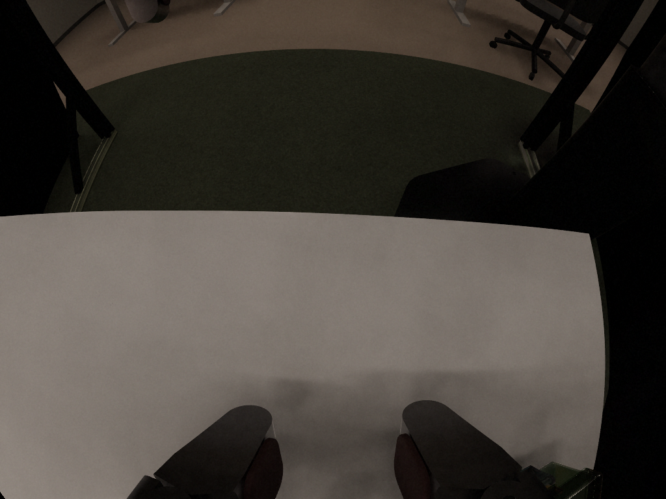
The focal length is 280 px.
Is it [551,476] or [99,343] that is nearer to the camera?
[551,476]

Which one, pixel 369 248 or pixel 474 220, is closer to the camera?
pixel 369 248

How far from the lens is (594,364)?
13.2 centimetres

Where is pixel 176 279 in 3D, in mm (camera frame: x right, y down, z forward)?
(-96, 18, 155)

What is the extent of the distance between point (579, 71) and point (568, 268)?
100.8 cm

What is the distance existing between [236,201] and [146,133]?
0.713 metres

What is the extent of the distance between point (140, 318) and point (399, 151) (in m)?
1.052

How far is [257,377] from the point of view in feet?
0.453

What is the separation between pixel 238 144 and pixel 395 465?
1.160 m

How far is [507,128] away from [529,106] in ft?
1.149

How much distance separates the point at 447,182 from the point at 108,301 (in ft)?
2.376

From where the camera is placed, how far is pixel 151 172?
40.04 inches

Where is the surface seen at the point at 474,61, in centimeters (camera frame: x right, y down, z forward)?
(85.9, -114.3, 131.0)

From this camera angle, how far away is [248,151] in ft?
3.400

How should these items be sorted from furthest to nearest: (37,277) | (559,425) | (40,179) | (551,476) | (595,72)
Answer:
(40,179) > (595,72) > (37,277) > (559,425) > (551,476)

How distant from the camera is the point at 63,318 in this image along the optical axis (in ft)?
0.469

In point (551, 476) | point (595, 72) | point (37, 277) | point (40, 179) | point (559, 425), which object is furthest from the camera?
point (40, 179)

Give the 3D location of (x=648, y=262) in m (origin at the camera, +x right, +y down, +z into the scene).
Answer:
(1.126, 0.048, 0.559)

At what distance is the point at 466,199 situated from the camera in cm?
66.3

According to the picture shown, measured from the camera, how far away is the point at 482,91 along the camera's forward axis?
1.194m

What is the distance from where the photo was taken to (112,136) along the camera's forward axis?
1.082 metres

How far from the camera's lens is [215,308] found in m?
0.150

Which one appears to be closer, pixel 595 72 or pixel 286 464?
pixel 286 464
